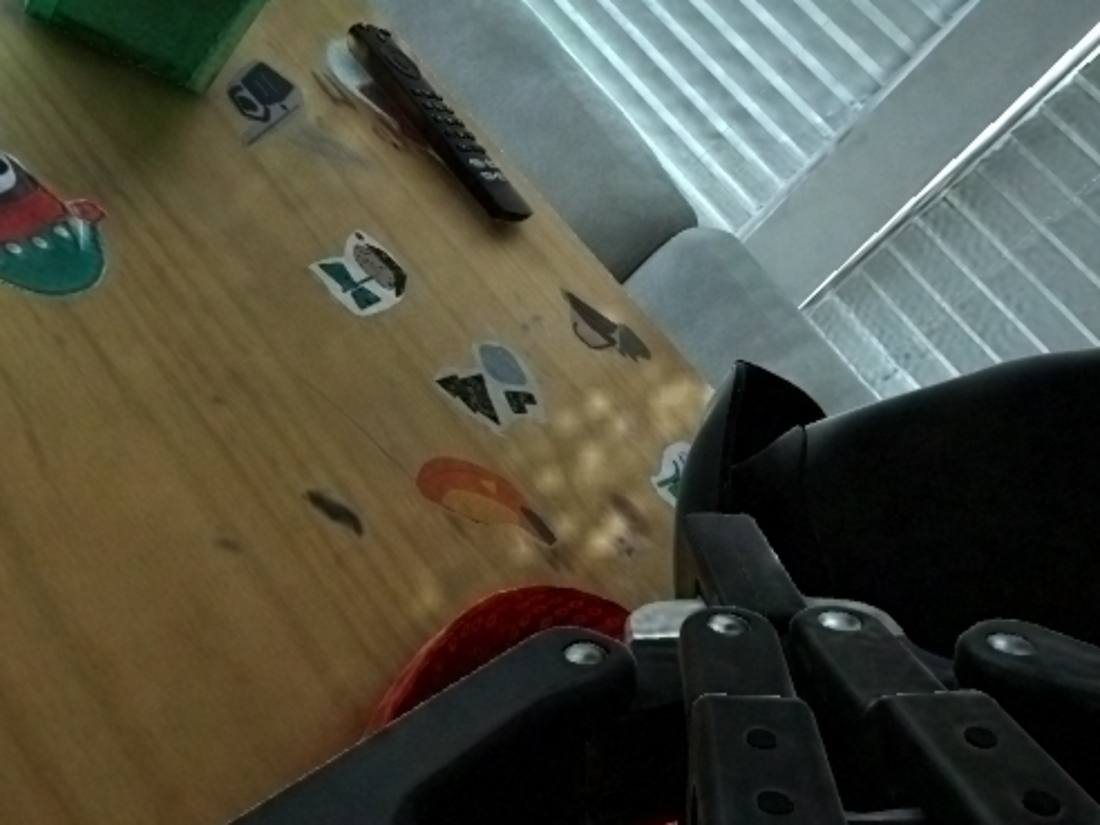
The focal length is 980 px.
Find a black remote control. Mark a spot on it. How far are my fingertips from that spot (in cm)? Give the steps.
Where the fingertips would meet: at (712, 569), depth ≈ 16.6 cm
Black remote control: at (488, 182), depth ≈ 55.7 cm
Ahead = object depth - fingertip depth = 55.7 - 16.6 = 39.1 cm
Right of the fingertips ≈ -6.0 cm
Down from the fingertips ≈ -14.8 cm
Straight-line distance = √(ahead² + right² + down²) = √(39.1² + (-6.0)² + (-14.8)²) = 42.2 cm
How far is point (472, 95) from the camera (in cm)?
165.7
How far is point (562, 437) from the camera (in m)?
0.445
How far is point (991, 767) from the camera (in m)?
0.086
